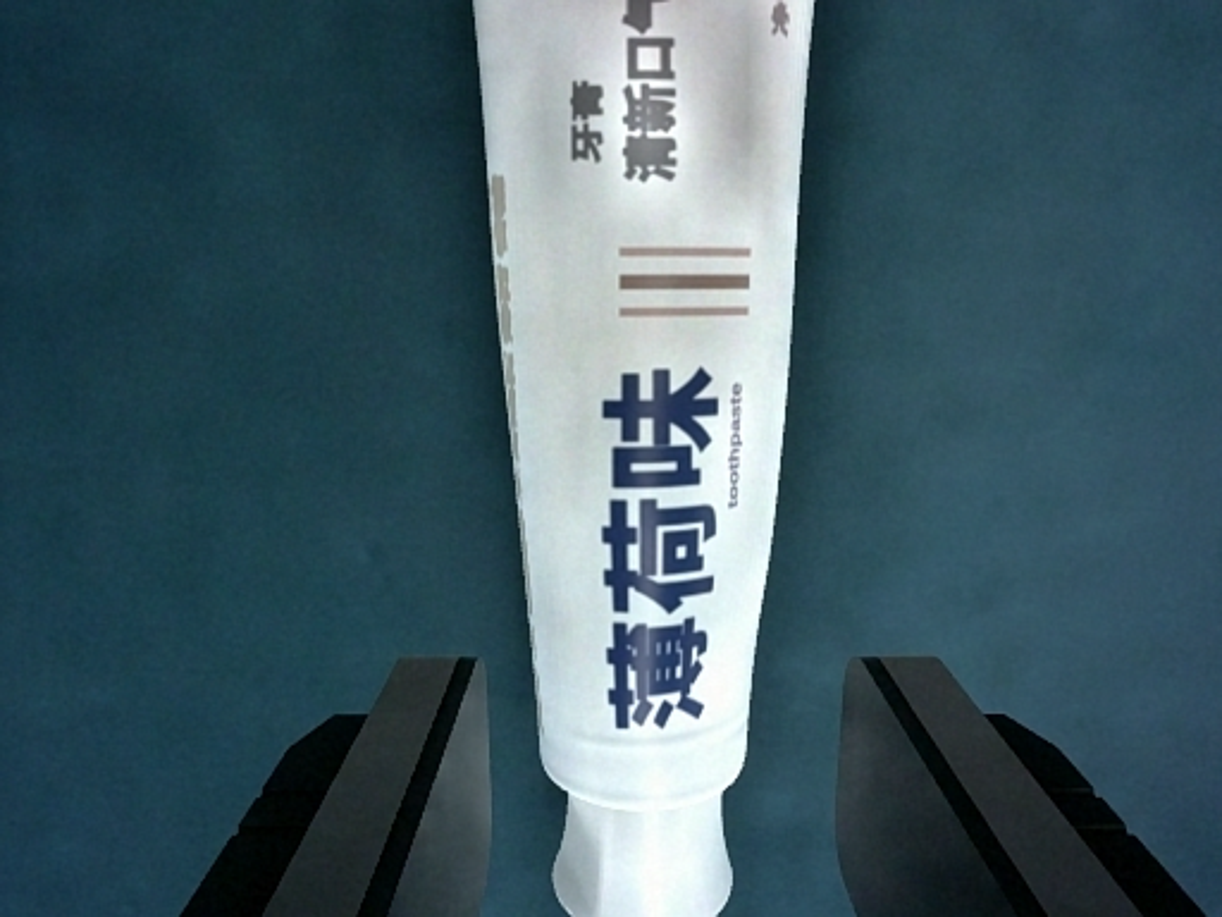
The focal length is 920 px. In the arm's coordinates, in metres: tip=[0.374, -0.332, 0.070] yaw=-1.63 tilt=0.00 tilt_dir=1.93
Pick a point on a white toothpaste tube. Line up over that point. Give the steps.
White toothpaste tube: at (674, 208)
Going straight down, the gripper lands at: (646, 555)
Offset right in the image ≈ 0.004 m
Offset up in the image ≈ 0.047 m
Image right, in the arm's axes = (cos(yaw), sin(yaw)) = (cos(-1.63), sin(-1.63)) = (-0.059, -0.998)
Image up, in the arm's axes = (-sin(yaw), cos(yaw)) = (0.998, -0.059)
Move = offset right × image right + offset up × image up = 0.004 × (-0.059, -0.998) + 0.047 × (0.998, -0.059) = (0.047, -0.007) m
New position = tip + move = (0.374, -0.332) + (0.047, -0.007) = (0.421, -0.339) m
Distance to move = √(0.047² + (-0.007)²) = 0.048 m
Lined up before the move (within 0.02 m)? 0.048 ≥ 0.02, so no
